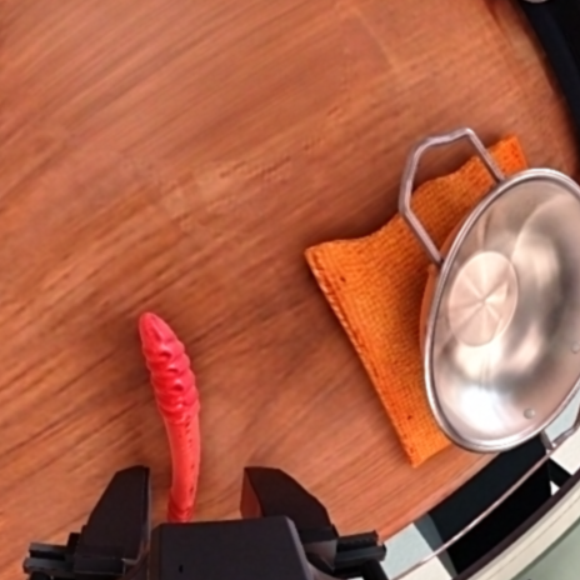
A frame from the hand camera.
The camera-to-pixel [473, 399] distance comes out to 6.5 inches.
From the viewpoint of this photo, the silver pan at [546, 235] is 6.3 inches away.
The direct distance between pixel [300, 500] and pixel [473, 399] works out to 3.4 inches.
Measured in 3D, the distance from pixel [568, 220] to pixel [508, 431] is 3.2 inches.
